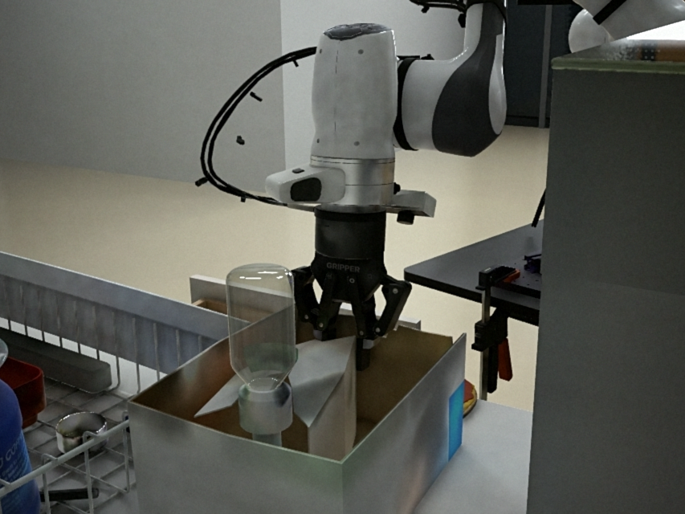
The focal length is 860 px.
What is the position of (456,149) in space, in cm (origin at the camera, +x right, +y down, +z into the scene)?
(11.9, -11.2, 89.4)

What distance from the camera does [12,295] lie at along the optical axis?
115.9 cm

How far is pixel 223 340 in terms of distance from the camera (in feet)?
2.81

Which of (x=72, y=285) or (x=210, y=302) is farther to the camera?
(x=210, y=302)

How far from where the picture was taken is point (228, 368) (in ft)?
2.86

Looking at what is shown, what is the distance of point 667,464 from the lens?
417mm

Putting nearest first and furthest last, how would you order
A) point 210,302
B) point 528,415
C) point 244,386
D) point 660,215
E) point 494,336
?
point 660,215
point 244,386
point 528,415
point 494,336
point 210,302

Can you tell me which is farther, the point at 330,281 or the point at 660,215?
the point at 330,281

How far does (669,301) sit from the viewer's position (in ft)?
1.29

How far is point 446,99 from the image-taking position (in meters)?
0.87

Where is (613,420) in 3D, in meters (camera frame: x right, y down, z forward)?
(0.134, 0.081, 0.425)

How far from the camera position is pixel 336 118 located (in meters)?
0.84

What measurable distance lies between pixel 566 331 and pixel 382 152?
45.6 cm

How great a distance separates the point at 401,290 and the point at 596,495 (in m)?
0.44

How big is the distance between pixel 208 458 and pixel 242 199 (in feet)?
1.27

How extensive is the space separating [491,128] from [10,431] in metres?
0.54

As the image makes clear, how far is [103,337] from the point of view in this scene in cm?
107.1
